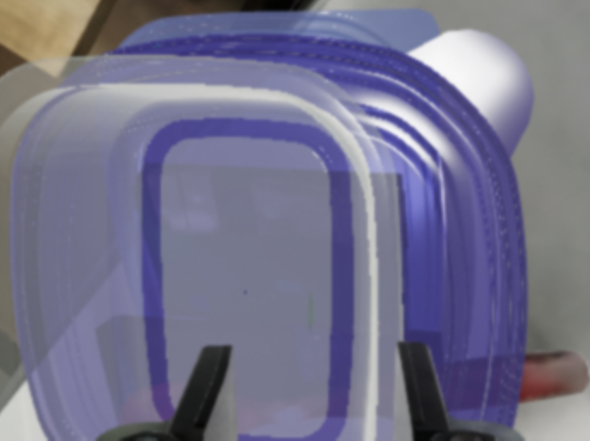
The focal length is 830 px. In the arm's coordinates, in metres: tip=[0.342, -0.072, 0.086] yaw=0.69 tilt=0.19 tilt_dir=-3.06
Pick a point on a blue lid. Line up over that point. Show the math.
Blue lid: pixel (371, 31)
Going straight down, the gripper lands at: (369, 283)
Offset right in the image ≈ -0.002 m
Offset up in the image ≈ 0.078 m
Image right, in the arm's axes = (cos(yaw), sin(yaw)) = (cos(0.69), sin(0.69)) = (0.771, 0.637)
Image up, in the arm's axes = (-sin(yaw), cos(yaw)) = (-0.637, 0.771)
Move = offset right × image right + offset up × image up = -0.002 × (0.771, 0.637) + 0.078 × (-0.637, 0.771) = (-0.051, 0.059) m
New position = tip + move = (0.342, -0.072) + (-0.051, 0.059) = (0.291, -0.013) m
Length of the move = √((-0.051)² + 0.059²) = 0.078 m
Already lined up (within 0.02 m)? 0.078 ≥ 0.02, so no
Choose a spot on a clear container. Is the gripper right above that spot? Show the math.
Clear container: pixel (19, 202)
Going straight down, the gripper lands at: (369, 283)
Offset right in the image ≈ -0.091 m
Offset up in the image ≈ 0.030 m
Image right, in the arm's axes = (cos(yaw), sin(yaw)) = (cos(0.69), sin(0.69)) = (0.771, 0.637)
Image up, in the arm's axes = (-sin(yaw), cos(yaw)) = (-0.637, 0.771)
Move = offset right × image right + offset up × image up = -0.091 × (0.771, 0.637) + 0.030 × (-0.637, 0.771) = (-0.089, -0.035) m
New position = tip + move = (0.342, -0.072) + (-0.089, -0.035) = (0.253, -0.107) m
Length of the move = √((-0.089)² + (-0.035)²) = 0.096 m
Lined up (within 0.02 m)? 0.096 ≥ 0.02, so no
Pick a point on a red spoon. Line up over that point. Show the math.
Red spoon: pixel (554, 378)
Going straight down, the gripper lands at: (369, 283)
Offset right in the image ≈ 0.058 m
Offset up in the image ≈ -0.029 m
Image right, in the arm's axes = (cos(yaw), sin(yaw)) = (cos(0.69), sin(0.69)) = (0.771, 0.637)
Image up, in the arm's axes = (-sin(yaw), cos(yaw)) = (-0.637, 0.771)
Move = offset right × image right + offset up × image up = 0.058 × (0.771, 0.637) + (-0.029) × (-0.637, 0.771) = (0.063, 0.015) m
New position = tip + move = (0.342, -0.072) + (0.063, 0.015) = (0.405, -0.057) m
Length of the move = √(0.063² + 0.015²) = 0.065 m
Already lined up (within 0.02 m)? 0.065 ≥ 0.02, so no
